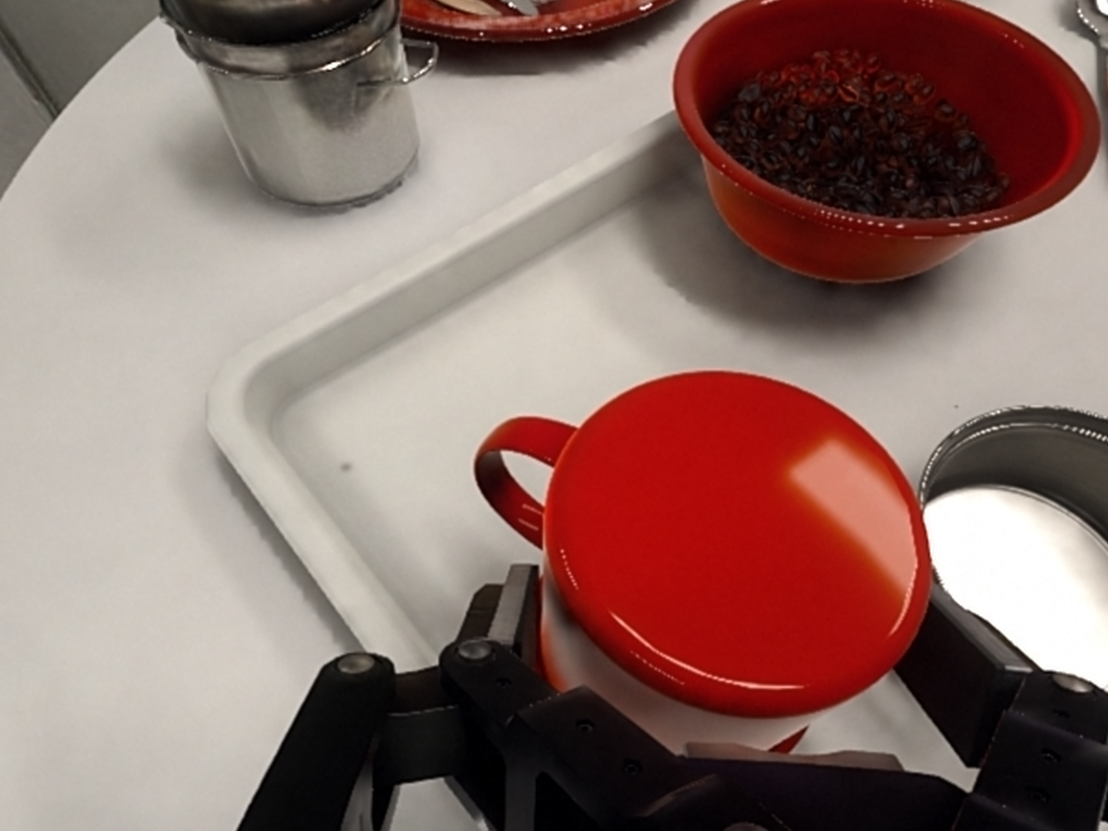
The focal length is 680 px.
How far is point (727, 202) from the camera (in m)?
0.280
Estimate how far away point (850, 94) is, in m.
0.304
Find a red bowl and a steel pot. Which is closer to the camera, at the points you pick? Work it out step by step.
Red bowl: at (758, 30), depth ~ 30.6 cm
Steel pot: at (283, 50), depth ~ 26.2 cm
Compare the depths: 26.2 < 30.6
Answer: steel pot
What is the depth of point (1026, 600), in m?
0.229
